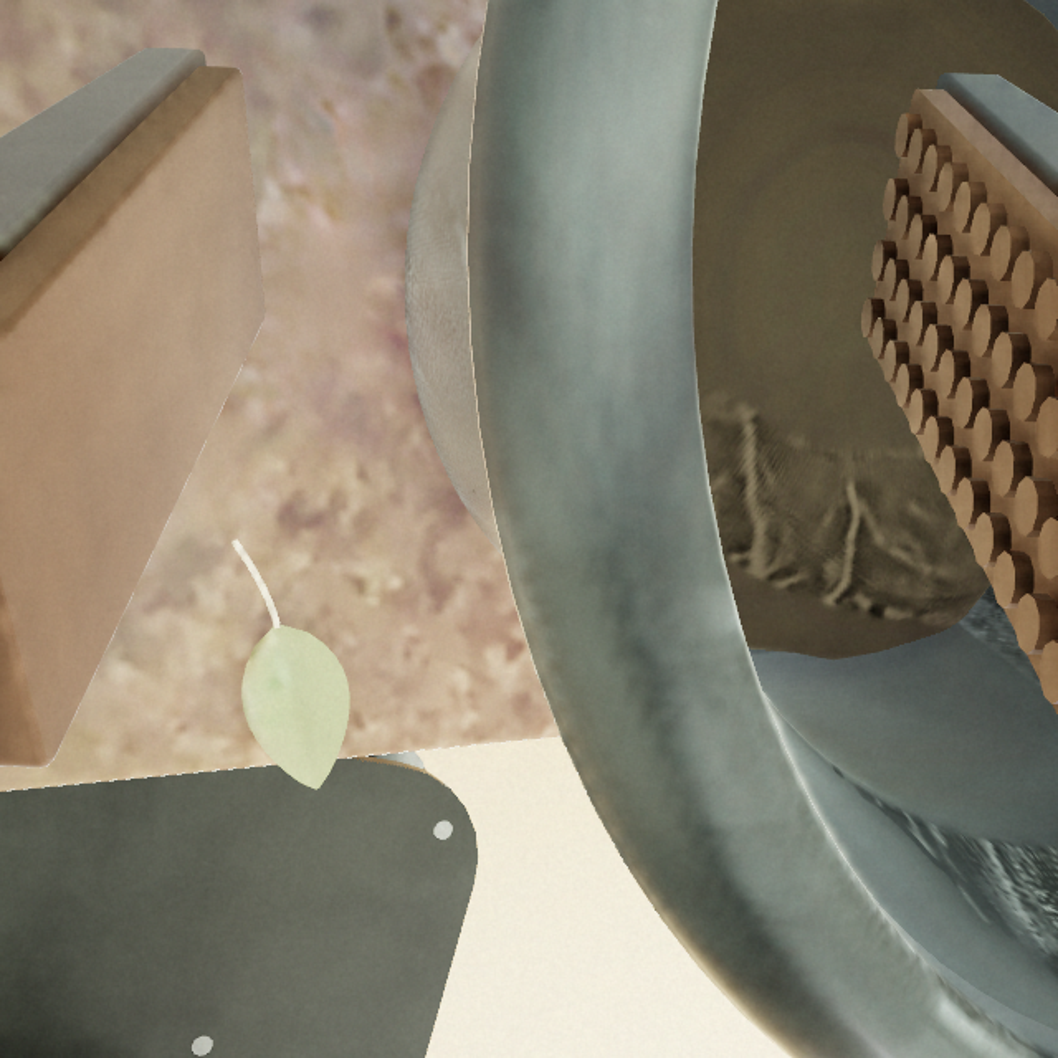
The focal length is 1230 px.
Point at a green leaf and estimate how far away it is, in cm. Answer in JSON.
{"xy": [280, 693], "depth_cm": 21.9}
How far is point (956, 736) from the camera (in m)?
0.207
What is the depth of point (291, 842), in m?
0.742
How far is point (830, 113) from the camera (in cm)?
21.3
